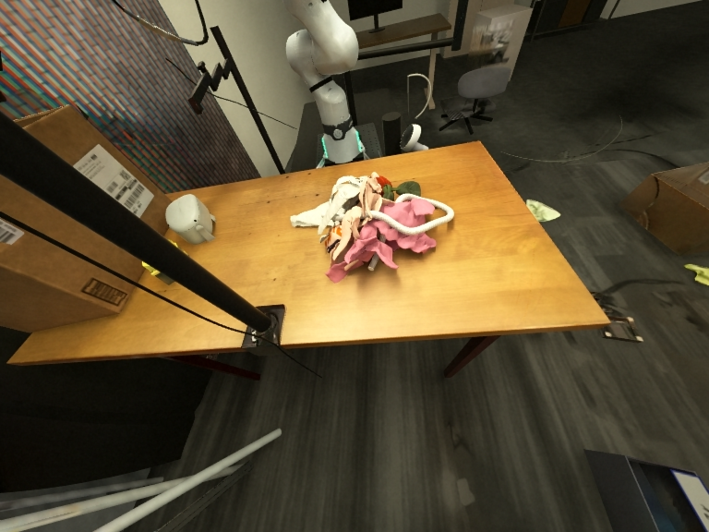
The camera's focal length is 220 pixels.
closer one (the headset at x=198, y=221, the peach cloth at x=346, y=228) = peach cloth
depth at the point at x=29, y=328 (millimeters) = 518
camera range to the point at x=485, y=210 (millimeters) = 514
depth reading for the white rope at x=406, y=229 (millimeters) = 420
